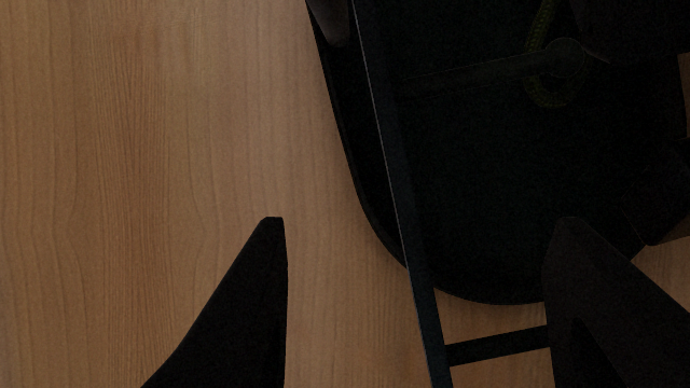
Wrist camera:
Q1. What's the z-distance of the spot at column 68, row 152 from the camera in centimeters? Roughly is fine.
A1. 33 cm

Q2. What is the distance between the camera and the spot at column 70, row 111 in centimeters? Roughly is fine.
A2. 33 cm

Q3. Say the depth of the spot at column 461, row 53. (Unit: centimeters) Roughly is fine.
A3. 32 cm

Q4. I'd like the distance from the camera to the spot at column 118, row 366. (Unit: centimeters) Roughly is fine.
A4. 35 cm

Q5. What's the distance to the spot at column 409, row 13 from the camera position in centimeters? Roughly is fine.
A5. 32 cm

